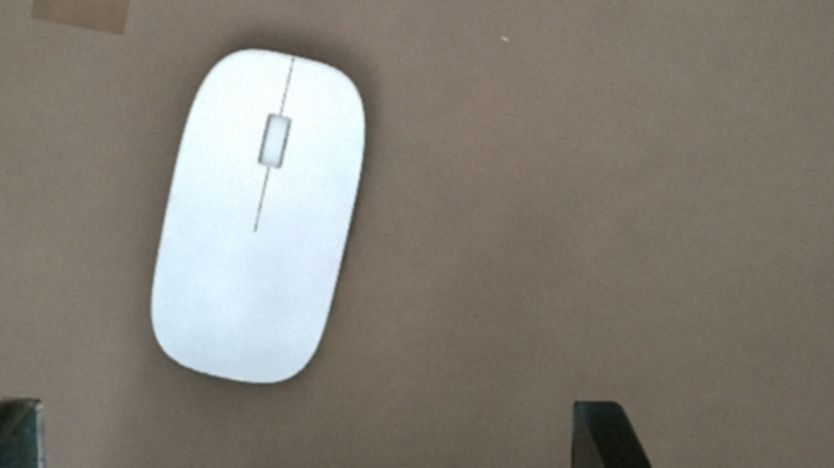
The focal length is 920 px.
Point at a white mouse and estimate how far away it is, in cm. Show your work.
Position in the image: (227, 275)
Endpoints: (222, 376), (293, 56)
Apparent size = √((293 − 222)² + (376 − 56)²) = 328 px
Real size ≈ 11.0 cm
Depth = focal length × real size / apparent size = 920 × 11.0 / 328 = 30.9 cm
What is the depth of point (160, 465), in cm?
33.1
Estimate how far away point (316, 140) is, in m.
0.285
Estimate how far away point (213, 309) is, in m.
0.295
